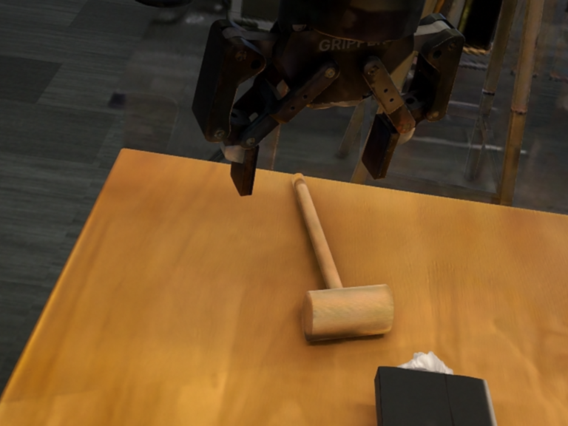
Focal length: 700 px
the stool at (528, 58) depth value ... 139.5 cm
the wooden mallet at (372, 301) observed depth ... 52.2 cm
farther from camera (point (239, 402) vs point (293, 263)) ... point (293, 263)
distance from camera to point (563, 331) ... 56.4 cm
